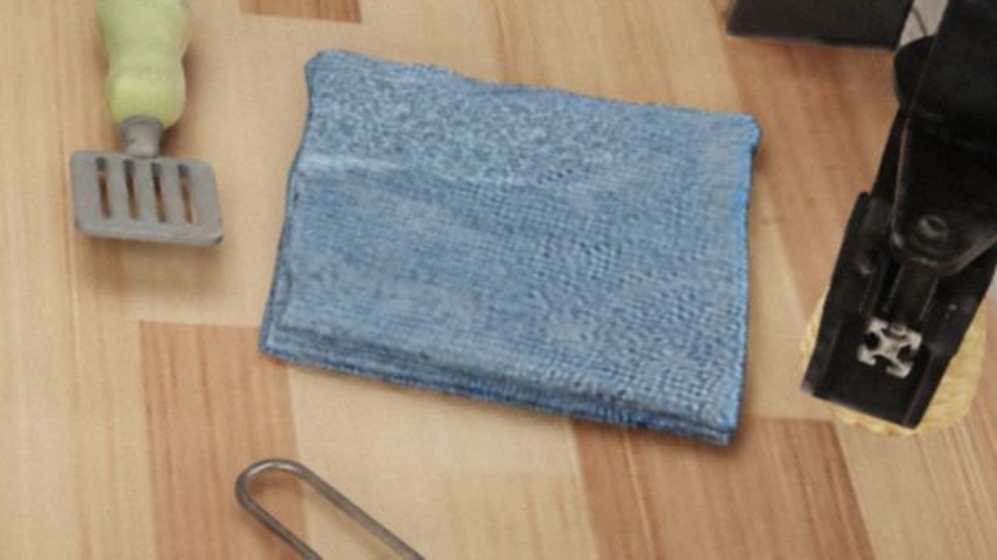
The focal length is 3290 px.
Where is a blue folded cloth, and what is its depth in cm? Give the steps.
Location: (493, 227)
Endpoints: (285, 205), (748, 283)
Apparent size = √((748 - 285)² + (283 - 205)²) = 470 px
Actual size ≈ 10.5 cm
Depth = focal length · actual size / apparent size = 3290 · 10.5 / 470 = 73.5 cm
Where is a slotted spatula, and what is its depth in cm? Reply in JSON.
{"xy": [140, 92], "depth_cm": 72.9}
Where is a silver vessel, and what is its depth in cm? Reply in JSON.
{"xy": [296, 546], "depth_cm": 64.7}
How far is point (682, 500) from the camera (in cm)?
68.9
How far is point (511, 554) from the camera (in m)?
0.67
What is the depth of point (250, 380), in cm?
68.8
